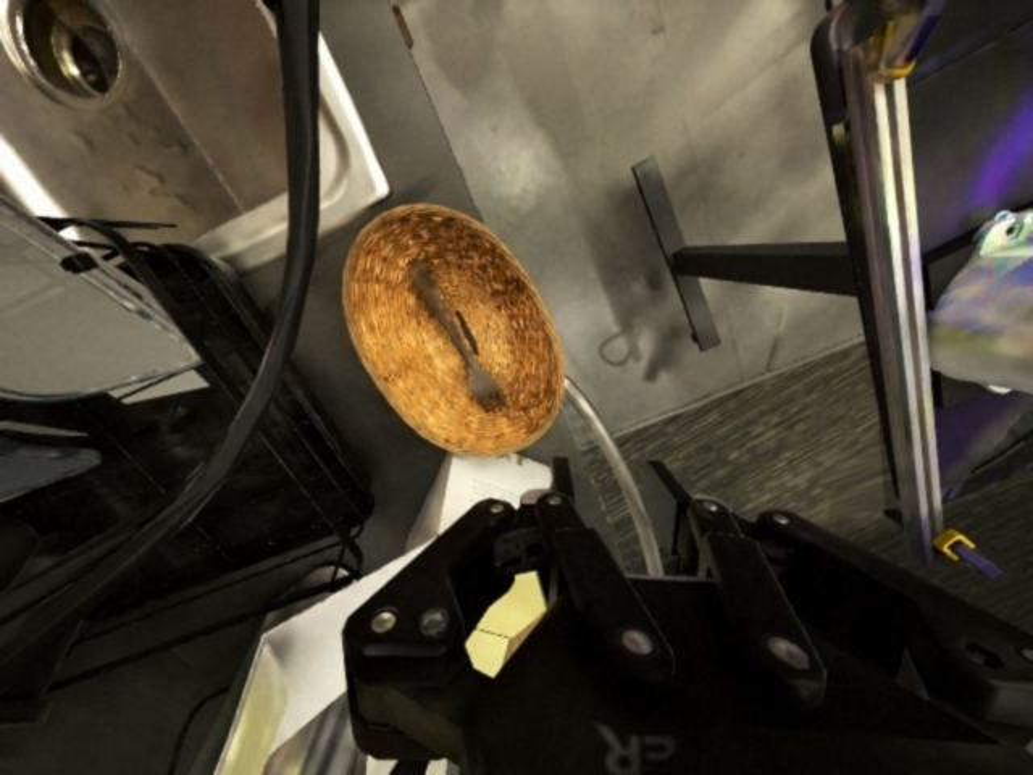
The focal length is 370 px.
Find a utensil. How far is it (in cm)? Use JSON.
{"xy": [483, 380], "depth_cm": 36.3}
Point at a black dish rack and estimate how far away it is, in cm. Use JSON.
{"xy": [268, 435], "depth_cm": 26.4}
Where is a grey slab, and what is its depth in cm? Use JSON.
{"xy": [33, 464], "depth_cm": 29.5}
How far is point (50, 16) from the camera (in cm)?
38.6
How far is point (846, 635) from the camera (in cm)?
9.3
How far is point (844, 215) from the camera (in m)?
0.38
